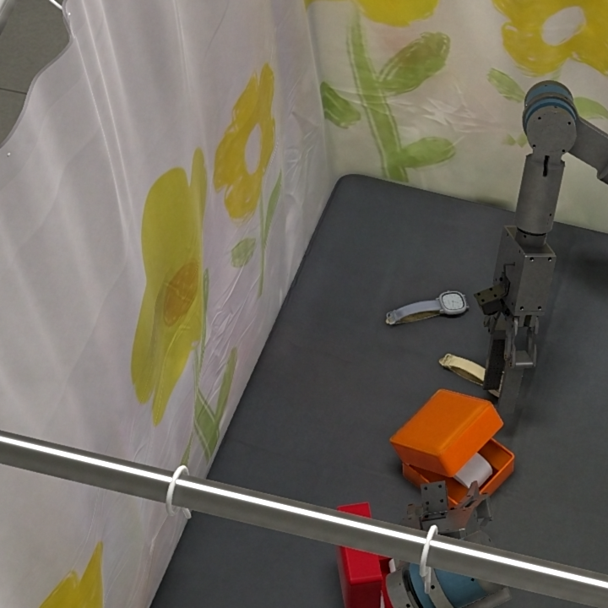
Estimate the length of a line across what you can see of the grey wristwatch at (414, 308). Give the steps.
Actual span ≈ 10.7 cm
Opposite edges: (386, 314), (466, 300)
Span in the image = √((466 - 386)² + (314 - 300)²) = 81 px
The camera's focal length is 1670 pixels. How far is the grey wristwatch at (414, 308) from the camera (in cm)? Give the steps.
Distance from the camera = focal length × actual span / span in the image = 1670 × 10.7 / 81 = 220.6 cm
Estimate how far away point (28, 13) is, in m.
3.470
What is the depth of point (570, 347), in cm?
220.2
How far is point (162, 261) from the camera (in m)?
1.607
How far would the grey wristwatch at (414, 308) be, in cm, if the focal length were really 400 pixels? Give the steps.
Distance from the camera = focal length × actual span / span in the image = 400 × 10.7 / 81 = 52.8 cm
